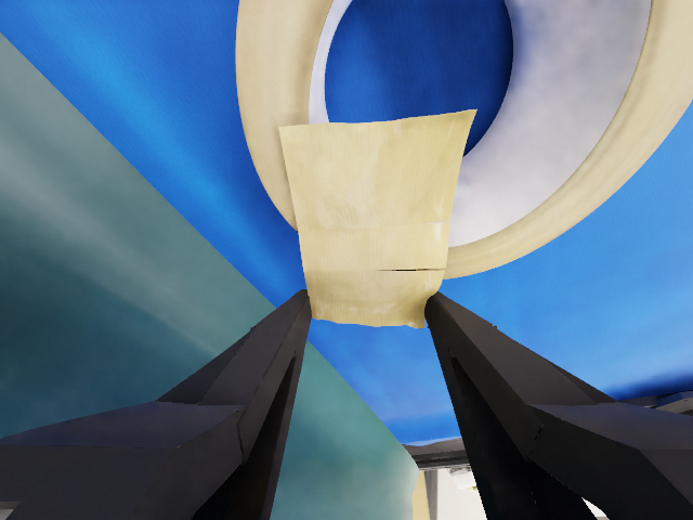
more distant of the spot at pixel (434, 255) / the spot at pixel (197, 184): The spot at pixel (197, 184).
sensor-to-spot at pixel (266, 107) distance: 0.062 meters.
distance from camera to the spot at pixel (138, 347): 0.128 meters.
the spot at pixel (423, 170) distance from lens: 0.071 meters.
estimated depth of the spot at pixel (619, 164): 0.071 meters.
